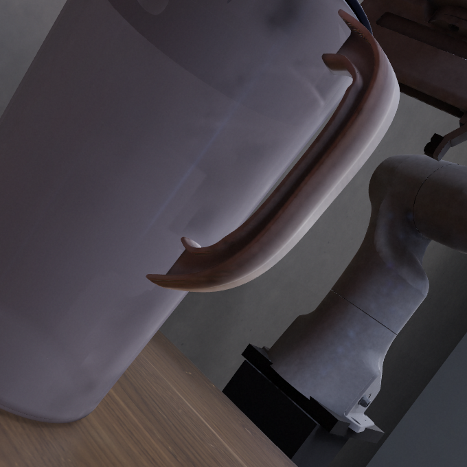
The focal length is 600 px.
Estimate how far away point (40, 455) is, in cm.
29.7
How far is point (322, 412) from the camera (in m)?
0.796
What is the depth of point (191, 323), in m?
1.502
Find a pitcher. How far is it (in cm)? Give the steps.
Pixel: (52, 288)
Opposite edges: (6, 107), (278, 261)
Span in pixels = √((278 - 6)² + (261 - 107)²) = 313 px
Physical span ≈ 15.8 cm
Depth = focal length × physical span / span in pixels = 600 × 15.8 / 313 = 30.3 cm
